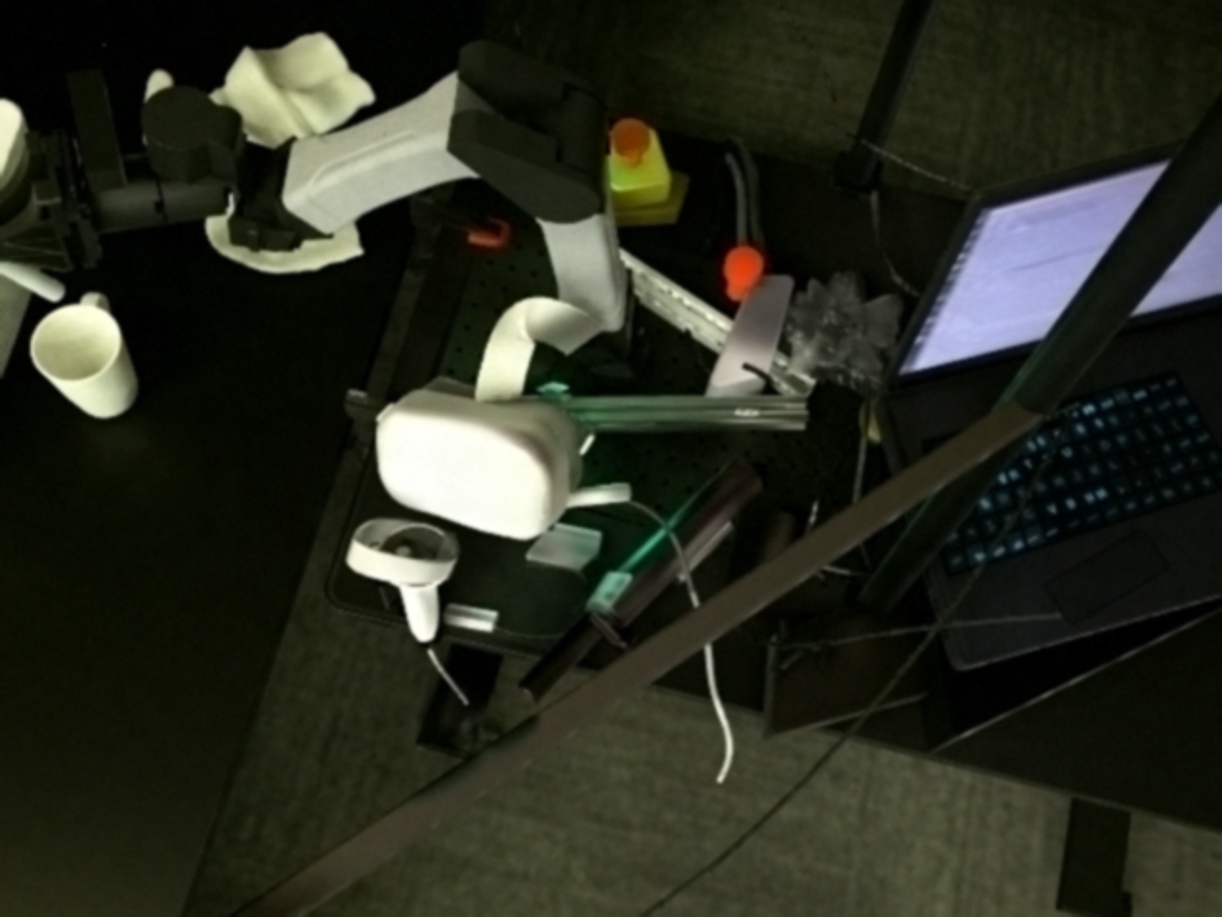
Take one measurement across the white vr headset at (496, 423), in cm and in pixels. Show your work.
Actual span: about 16.3 cm
Endpoints: (376, 444), (568, 411)
Apparent span = sqrt((568 - 376)^2 + (444 - 411)^2) = 195 px
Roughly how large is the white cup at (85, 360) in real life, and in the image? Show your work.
Actual span: about 12.2 cm
Endpoints: (59, 308), (113, 416)
Apparent span = sqrt((113 - 59)^2 + (416 - 308)^2) = 121 px
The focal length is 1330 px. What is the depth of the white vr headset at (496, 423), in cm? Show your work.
Distance from the camera = focal length * actual span / apparent span = 1330 * 16.3 / 195 = 111.2 cm
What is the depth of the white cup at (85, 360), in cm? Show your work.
Distance from the camera = focal length * actual span / apparent span = 1330 * 12.2 / 121 = 134.1 cm
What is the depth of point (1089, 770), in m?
1.211
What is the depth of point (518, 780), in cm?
194.2
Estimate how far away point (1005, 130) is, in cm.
243.5
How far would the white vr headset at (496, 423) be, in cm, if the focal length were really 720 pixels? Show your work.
Distance from the camera = focal length * actual span / apparent span = 720 * 16.3 / 195 = 60.2 cm
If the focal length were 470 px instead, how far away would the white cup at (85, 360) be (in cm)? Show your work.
Distance from the camera = focal length * actual span / apparent span = 470 * 12.2 / 121 = 47.4 cm
